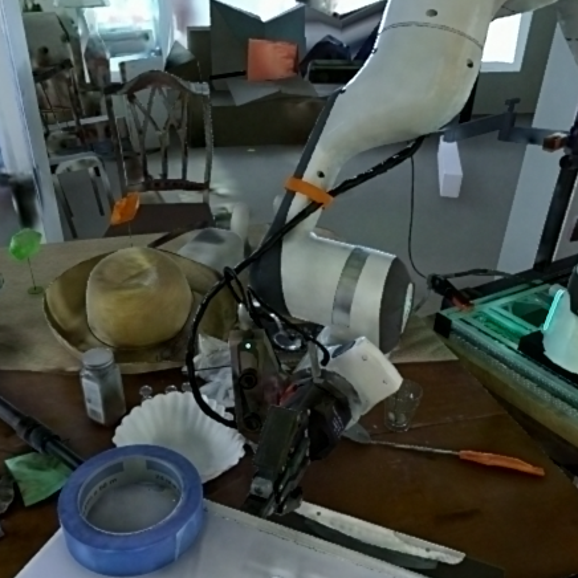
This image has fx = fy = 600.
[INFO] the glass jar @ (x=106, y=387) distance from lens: 795 millimetres
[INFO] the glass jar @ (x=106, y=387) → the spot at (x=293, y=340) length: 348 millimetres
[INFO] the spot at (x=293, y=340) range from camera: 1026 millimetres
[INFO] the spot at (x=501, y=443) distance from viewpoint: 833 millimetres
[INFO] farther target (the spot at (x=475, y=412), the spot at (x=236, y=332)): the spot at (x=475, y=412)
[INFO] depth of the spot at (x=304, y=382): 623 millimetres
